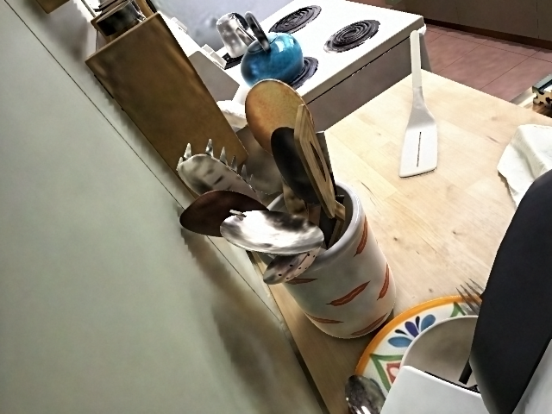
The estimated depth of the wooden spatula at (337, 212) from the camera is 453 mm.
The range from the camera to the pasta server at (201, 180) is 414 mm.
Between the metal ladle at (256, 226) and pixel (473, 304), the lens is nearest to the metal ladle at (256, 226).
